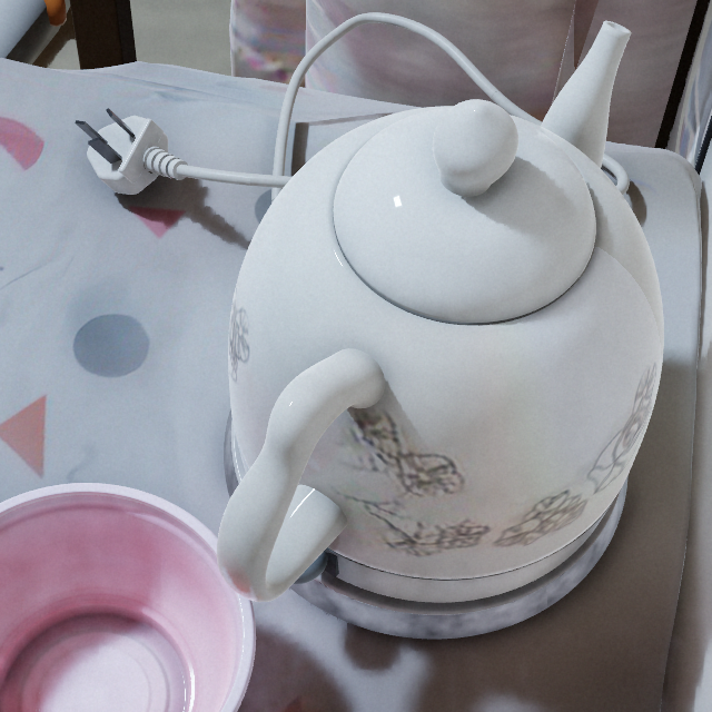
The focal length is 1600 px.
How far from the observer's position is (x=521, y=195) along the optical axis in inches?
19.40

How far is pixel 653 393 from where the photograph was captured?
1.797 feet

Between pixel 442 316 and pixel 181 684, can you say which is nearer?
pixel 442 316

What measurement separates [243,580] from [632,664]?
0.581ft

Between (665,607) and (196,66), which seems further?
(196,66)

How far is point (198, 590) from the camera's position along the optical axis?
57.2cm

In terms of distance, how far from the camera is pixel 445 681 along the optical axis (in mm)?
587

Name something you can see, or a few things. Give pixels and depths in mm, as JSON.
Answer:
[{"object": "white power cord", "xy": [131, 157], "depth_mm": 683}, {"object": "white ceramic kettle", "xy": [441, 414], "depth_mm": 497}]

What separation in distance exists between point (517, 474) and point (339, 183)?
11.0 centimetres

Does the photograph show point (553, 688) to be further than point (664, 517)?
No

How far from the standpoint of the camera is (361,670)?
58.8 cm

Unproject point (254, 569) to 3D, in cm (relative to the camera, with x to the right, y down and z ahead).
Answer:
(-3.1, 6.5, 48.5)

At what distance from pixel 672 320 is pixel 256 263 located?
0.731ft

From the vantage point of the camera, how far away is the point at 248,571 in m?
0.486

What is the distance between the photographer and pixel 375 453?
51.0cm

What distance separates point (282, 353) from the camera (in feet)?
1.698

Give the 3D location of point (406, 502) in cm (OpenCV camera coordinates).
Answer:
(1.6, 4.8, 52.1)

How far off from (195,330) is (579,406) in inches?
8.45
